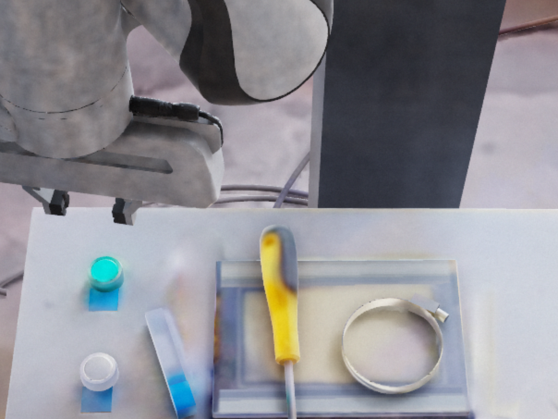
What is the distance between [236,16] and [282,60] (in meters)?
0.044

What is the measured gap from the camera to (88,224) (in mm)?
1001

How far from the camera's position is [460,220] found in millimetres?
1006

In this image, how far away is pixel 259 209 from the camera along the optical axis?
3.318 feet

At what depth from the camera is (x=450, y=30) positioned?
95.5 cm

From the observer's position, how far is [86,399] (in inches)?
35.61

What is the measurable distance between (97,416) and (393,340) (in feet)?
0.778

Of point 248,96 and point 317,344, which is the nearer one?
point 248,96

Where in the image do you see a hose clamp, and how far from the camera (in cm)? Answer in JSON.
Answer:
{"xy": [416, 306], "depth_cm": 93.2}

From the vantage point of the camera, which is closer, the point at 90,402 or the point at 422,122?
the point at 90,402

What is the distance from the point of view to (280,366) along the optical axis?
0.914 metres

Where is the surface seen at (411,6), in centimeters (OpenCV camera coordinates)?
(10.5, -15.9, 93.3)

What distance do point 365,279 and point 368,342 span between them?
2.32 inches

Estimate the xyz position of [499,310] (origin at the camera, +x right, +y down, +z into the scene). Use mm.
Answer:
(180, 82, 954)

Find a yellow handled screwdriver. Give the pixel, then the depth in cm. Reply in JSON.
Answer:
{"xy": [276, 264], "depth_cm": 93.6}

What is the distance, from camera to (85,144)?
76.3 centimetres

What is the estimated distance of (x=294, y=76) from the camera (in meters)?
0.694

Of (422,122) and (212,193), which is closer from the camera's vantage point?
(212,193)

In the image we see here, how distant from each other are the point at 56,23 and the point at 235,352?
0.340 metres
